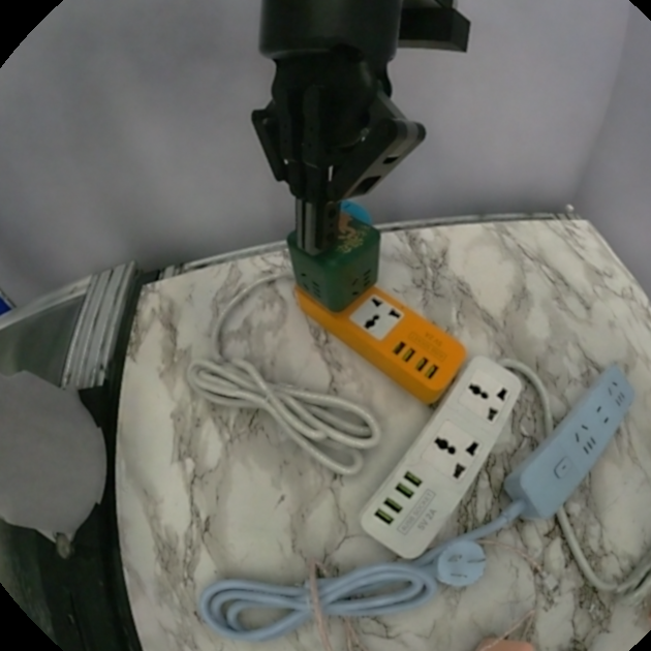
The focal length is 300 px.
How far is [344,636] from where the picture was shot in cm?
13.1

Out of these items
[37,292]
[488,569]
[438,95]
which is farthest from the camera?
[37,292]

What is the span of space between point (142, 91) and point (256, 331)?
0.974ft

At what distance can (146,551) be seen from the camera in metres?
0.172

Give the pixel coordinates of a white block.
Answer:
(451, 468)

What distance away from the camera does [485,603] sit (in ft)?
0.423

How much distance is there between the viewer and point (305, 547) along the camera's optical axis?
176mm

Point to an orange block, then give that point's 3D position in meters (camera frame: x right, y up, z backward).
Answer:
[396,337], at (0.056, -0.009, -0.229)

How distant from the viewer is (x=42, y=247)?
0.309 meters

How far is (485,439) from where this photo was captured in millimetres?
176

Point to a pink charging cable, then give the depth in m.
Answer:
[349, 627], 0.132 m

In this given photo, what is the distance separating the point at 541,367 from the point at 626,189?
37.6cm

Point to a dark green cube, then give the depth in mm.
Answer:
(344, 260), 200 mm

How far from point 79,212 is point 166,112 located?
193 mm

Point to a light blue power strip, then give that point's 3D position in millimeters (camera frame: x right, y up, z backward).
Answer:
(603, 413), at (235, -76, -164)

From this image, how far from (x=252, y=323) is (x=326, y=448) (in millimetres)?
140

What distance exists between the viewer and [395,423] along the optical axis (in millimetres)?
222

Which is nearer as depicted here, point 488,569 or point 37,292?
point 488,569

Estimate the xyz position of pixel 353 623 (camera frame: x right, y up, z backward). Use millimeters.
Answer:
(15, -216, -137)

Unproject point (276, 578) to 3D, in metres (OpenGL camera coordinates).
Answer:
(-0.040, -0.187, -0.163)

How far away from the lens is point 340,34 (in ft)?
0.276

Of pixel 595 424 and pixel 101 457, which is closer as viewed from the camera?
pixel 595 424
